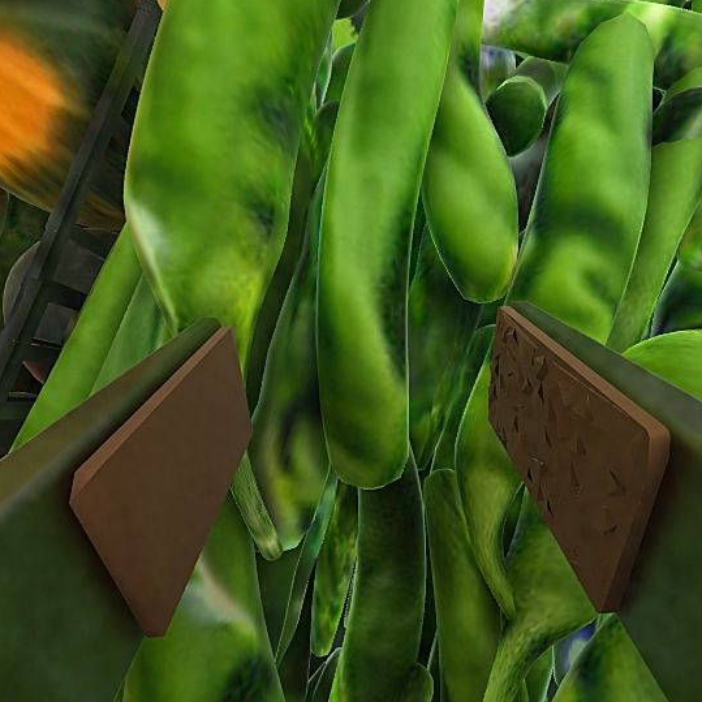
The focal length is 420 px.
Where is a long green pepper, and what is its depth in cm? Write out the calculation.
Pixel: (384, 104)
Edge pixels: (325, 181), (419, 191)
Apparent size = sqrt((419 - 325)**2 + (191 - 181)**2) = 95 px
True size ~ 2.3 cm
Depth = focal length * true size / apparent size = 420 * 2.3 / 95 = 10.2 cm
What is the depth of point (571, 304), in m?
0.10
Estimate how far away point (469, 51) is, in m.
0.11
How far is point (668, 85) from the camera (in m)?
0.13
